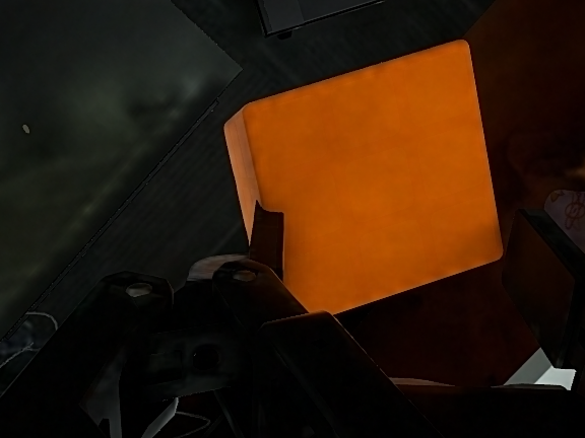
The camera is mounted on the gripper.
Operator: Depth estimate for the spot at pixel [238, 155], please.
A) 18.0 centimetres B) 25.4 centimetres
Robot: A
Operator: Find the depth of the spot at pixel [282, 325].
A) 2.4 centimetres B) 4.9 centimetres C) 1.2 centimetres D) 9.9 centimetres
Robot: D
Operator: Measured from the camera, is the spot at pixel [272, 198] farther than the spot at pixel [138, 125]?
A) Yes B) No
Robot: B
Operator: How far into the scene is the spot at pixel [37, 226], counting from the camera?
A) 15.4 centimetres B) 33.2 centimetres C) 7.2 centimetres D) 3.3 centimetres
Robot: B
